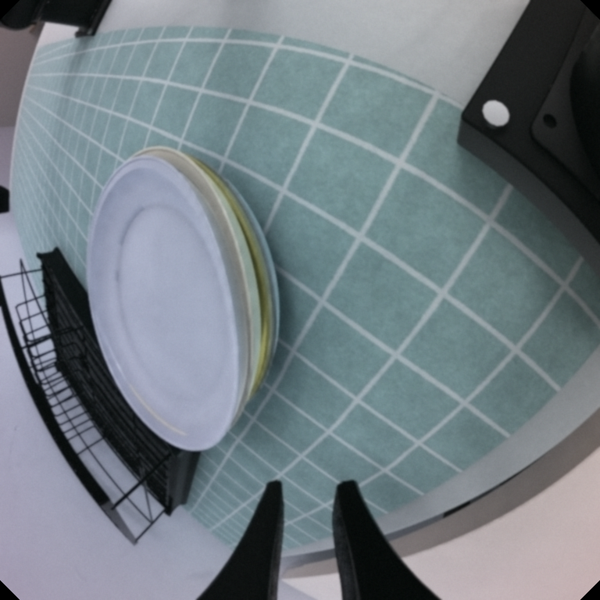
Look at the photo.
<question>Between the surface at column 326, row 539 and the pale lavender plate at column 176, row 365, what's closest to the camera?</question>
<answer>the pale lavender plate at column 176, row 365</answer>
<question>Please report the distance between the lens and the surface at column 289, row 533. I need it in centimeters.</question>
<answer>about 24.9 cm</answer>
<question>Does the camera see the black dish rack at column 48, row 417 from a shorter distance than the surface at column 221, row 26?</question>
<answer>no</answer>
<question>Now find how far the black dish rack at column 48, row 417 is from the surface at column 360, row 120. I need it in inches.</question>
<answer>about 12.7 in</answer>
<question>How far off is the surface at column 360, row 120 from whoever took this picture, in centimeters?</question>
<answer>about 11.4 cm</answer>
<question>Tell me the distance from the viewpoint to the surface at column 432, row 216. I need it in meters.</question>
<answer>about 0.113 m</answer>
